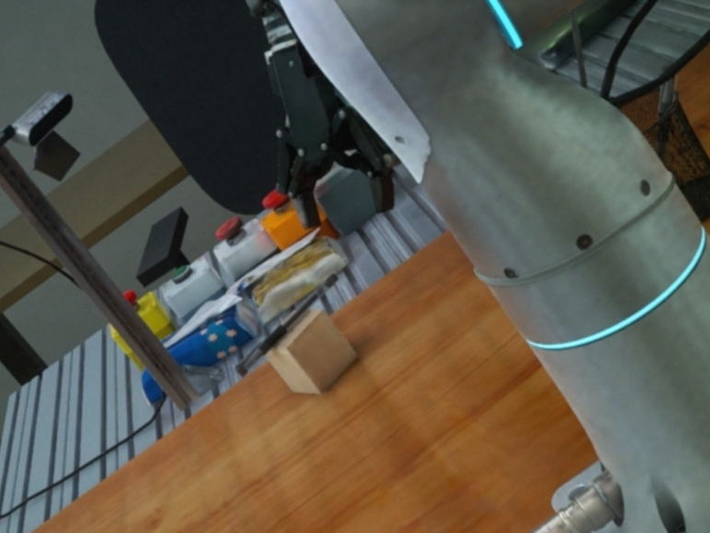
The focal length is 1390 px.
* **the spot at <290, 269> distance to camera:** 1.68 m
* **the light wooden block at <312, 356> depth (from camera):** 1.40 m
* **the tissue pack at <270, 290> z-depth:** 1.67 m
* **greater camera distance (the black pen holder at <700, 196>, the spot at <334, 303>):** The spot at <334, 303>
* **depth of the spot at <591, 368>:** 0.80 m
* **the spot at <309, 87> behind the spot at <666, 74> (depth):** 0.54 m
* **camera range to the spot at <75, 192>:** 3.26 m
